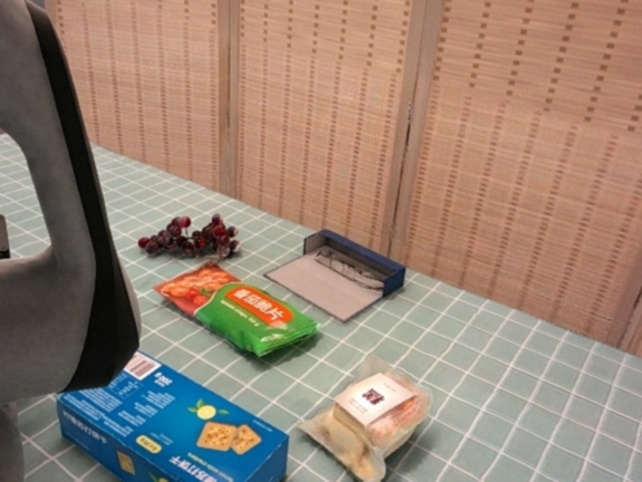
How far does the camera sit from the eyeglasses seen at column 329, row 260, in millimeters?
The distance between the lens and the eyeglasses seen at column 329, row 260 is 886 mm.
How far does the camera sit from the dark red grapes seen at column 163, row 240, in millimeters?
The distance between the lens and the dark red grapes seen at column 163, row 240 is 877 mm.
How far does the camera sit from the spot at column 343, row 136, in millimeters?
The distance between the lens and the spot at column 343, row 136 is 1235 mm.
